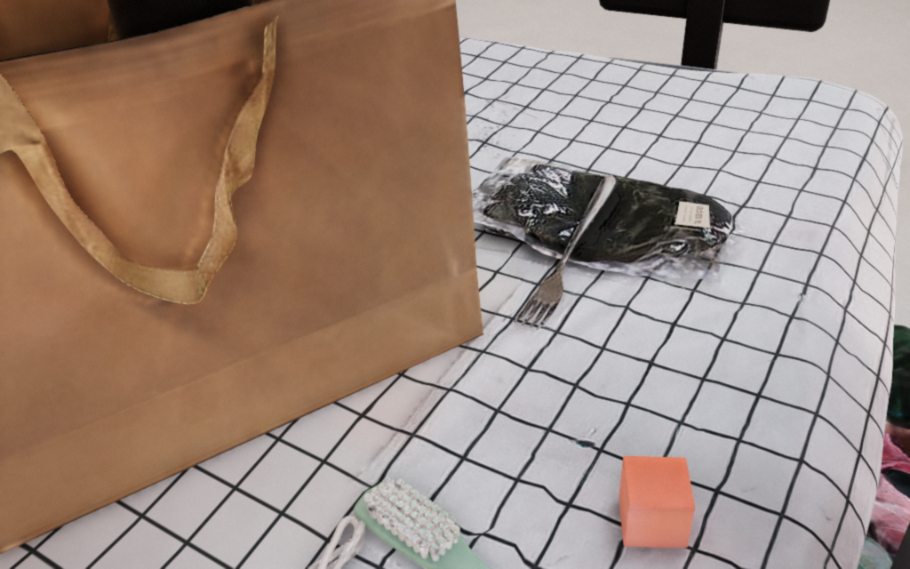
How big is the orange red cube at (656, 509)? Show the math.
True size ≈ 5.1 cm
Edge pixels: (656, 457), (656, 547)
Apparent size = 547 - 457 = 90 px
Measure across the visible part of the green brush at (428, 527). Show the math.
True size ≈ 3.3 cm
Edge pixels: (407, 557), (442, 510)
Apparent size = √((442 - 407)² + (557 - 510)²) = 59 px
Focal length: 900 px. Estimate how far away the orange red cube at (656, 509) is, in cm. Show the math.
Distance = focal length · true size / apparent size = 900 · 5.1 / 90 = 51.0 cm
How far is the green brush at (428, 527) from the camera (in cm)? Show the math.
Distance = focal length · true size / apparent size = 900 · 3.3 / 59 = 50.3 cm
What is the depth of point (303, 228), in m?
0.55
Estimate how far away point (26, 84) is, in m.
0.42
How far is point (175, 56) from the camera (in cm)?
44.2
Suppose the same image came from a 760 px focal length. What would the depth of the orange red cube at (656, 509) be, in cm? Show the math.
Distance = focal length · true size / apparent size = 760 · 5.1 / 90 = 43.1 cm
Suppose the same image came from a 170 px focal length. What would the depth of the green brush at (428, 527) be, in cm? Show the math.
Distance = focal length · true size / apparent size = 170 · 3.3 / 59 = 9.5 cm
